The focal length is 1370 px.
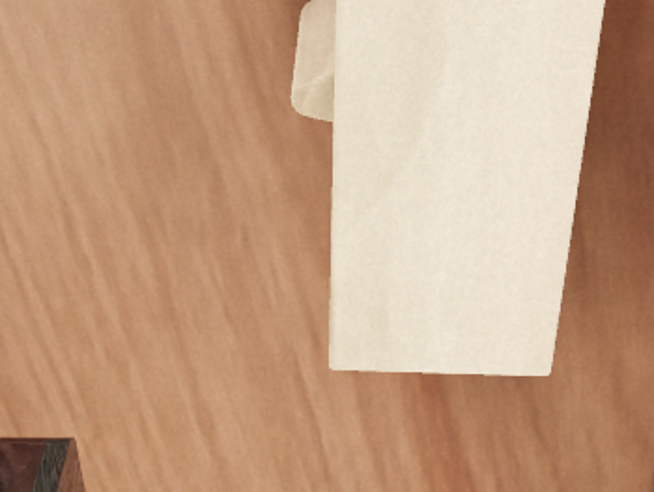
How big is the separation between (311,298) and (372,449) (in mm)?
35

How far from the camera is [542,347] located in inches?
6.89

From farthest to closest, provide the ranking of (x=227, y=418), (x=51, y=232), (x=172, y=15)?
(x=227, y=418) → (x=51, y=232) → (x=172, y=15)

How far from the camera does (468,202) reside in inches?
6.40

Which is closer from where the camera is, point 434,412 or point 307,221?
point 307,221

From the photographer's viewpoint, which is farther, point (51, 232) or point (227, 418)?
point (227, 418)

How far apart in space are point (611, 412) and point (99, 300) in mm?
89

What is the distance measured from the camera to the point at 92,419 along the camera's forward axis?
0.24 metres

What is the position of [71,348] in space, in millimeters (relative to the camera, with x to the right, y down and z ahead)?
(-42, 17, 231)

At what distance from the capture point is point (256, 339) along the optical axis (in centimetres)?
22.8

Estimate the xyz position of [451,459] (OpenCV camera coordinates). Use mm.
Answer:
(22, 38, 243)

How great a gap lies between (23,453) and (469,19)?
0.212 ft

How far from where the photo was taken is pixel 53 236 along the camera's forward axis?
0.714ft

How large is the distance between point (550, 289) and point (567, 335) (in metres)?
0.06

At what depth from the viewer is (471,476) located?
0.24 meters

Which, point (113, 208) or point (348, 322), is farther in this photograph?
point (113, 208)

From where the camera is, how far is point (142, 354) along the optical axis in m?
0.23

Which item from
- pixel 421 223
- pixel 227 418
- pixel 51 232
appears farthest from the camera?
pixel 227 418

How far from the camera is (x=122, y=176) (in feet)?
0.69

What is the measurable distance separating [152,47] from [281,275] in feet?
0.14

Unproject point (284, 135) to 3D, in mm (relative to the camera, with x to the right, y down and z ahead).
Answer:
(-6, -16, 205)

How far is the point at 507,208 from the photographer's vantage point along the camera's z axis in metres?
0.16

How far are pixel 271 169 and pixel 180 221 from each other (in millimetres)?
18
